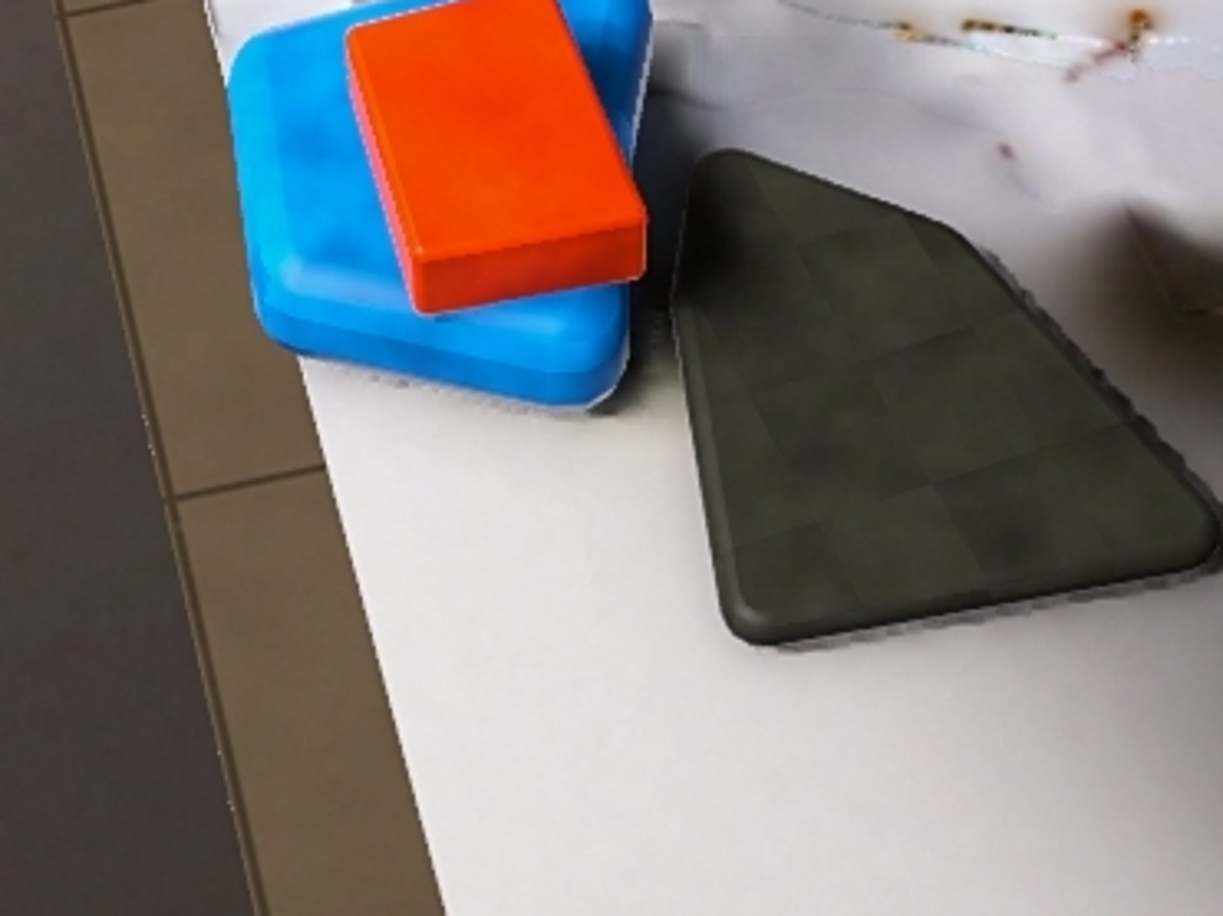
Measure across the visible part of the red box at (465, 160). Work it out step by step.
Real size ≈ 6.9 cm
Edge pixels: (379, 186), (609, 118)
Size in the image = sqrt((609 - 379)^2 + (186 - 118)^2) = 240 px
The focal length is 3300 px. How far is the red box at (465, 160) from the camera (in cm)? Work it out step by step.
Depth = focal length * real size / size in the image = 3300 * 6.9 / 240 = 94.9 cm
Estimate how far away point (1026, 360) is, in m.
0.944
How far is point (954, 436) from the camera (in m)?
0.930
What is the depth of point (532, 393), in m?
0.952
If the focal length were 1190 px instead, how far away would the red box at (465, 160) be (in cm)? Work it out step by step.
Depth = focal length * real size / size in the image = 1190 * 6.9 / 240 = 34.2 cm
